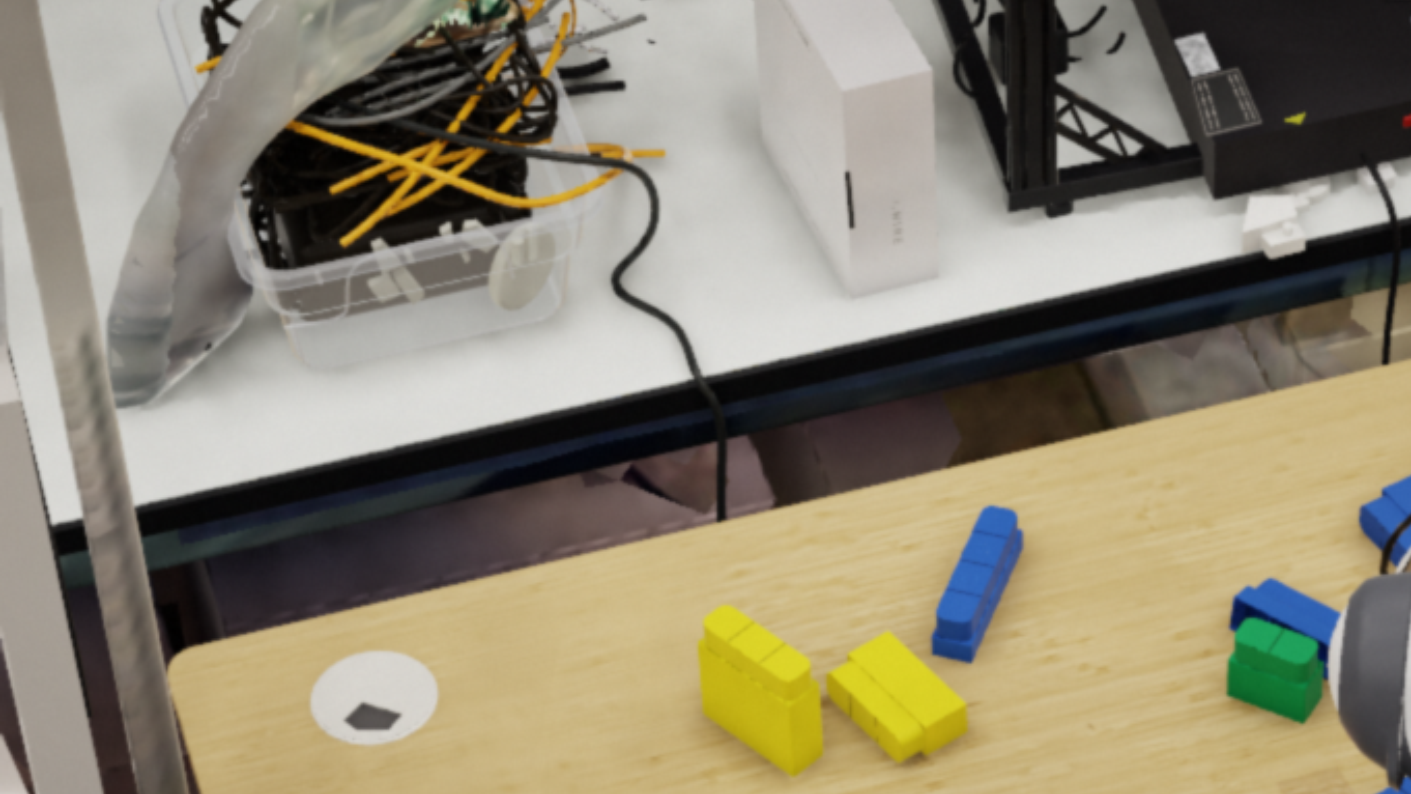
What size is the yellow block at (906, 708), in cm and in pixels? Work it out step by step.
Physical size ≈ 10.0 cm
Edge pixels: (848, 653), (944, 745)
Size in the image = √((944 - 848)² + (745 - 653)²) = 133 px
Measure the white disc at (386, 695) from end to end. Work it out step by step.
Physical size ≈ 9.0 cm
Edge pixels: (313, 695), (434, 695)
Size in the image = 434 - 313 = 121 px
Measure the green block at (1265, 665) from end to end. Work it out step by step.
Physical size ≈ 6.9 cm
Edge pixels: (1232, 653), (1321, 686)
Size in the image = √((1321 - 1232)² + (686 - 653)²) = 95 px
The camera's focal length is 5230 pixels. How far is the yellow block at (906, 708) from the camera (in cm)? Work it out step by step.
Distance = focal length × physical size / size in the image = 5230 × 10.0 / 133 = 393.2 cm
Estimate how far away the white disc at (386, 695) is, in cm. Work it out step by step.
Distance = focal length × physical size / size in the image = 5230 × 9.0 / 121 = 389.0 cm
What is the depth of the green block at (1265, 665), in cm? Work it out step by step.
Distance = focal length × physical size / size in the image = 5230 × 6.9 / 95 = 379.9 cm
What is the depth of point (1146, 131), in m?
4.19
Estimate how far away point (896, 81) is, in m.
3.92
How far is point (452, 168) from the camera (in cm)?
396.4
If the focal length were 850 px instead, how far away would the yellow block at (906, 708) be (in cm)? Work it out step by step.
Distance = focal length × physical size / size in the image = 850 × 10.0 / 133 = 63.9 cm
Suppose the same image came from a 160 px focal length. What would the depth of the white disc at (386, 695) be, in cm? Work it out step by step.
Distance = focal length × physical size / size in the image = 160 × 9.0 / 121 = 11.9 cm
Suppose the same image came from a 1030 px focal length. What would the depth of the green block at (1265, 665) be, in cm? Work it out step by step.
Distance = focal length × physical size / size in the image = 1030 × 6.9 / 95 = 74.8 cm
